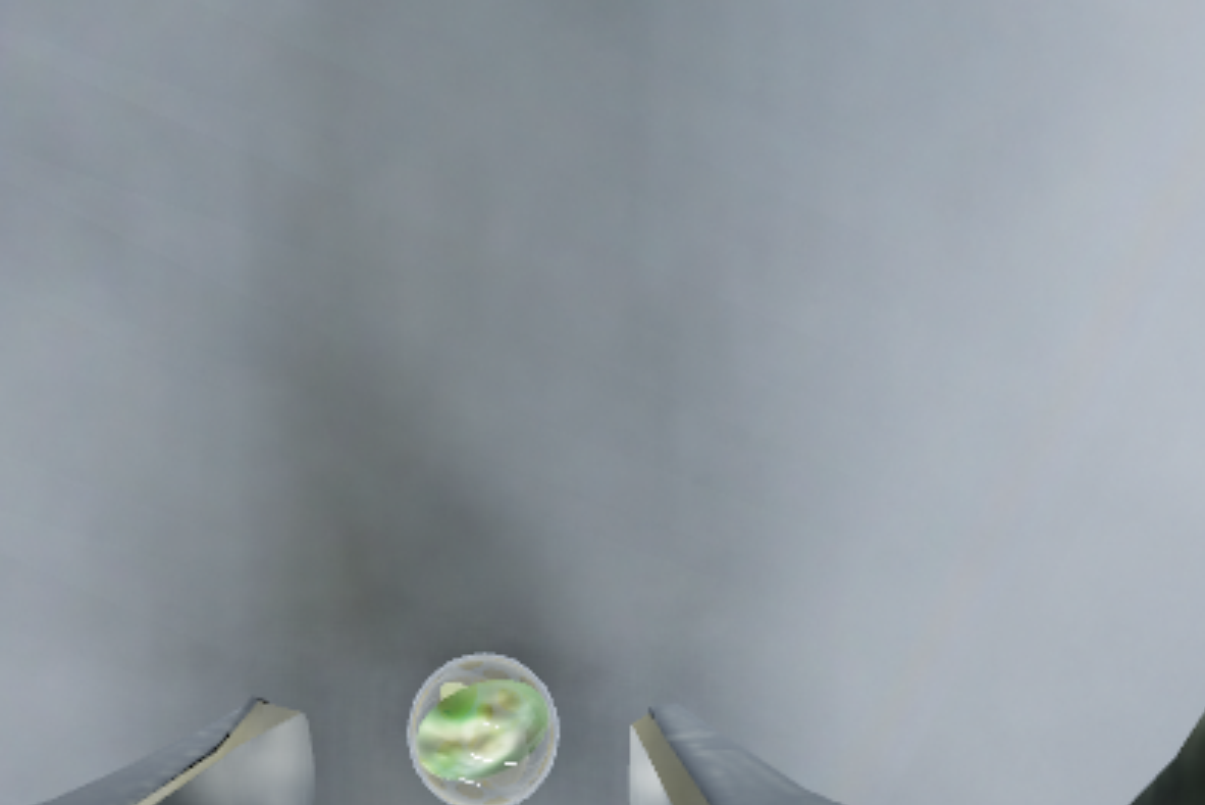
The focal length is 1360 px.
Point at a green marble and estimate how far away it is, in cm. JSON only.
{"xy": [506, 714], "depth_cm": 12.4}
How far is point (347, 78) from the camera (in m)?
0.12
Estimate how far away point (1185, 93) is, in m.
0.12
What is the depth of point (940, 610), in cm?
13.4
